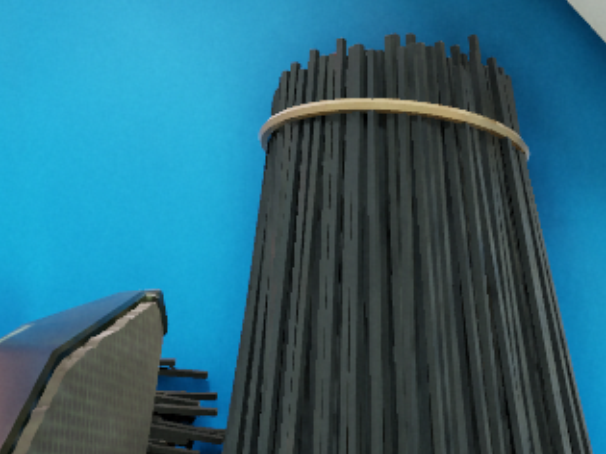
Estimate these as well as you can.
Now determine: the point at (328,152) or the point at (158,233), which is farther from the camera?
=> the point at (158,233)
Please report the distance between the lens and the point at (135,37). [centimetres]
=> ~16.8 cm
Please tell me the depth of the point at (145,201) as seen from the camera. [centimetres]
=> ~16.0 cm
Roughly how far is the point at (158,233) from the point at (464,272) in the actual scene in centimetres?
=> ~5.6 cm
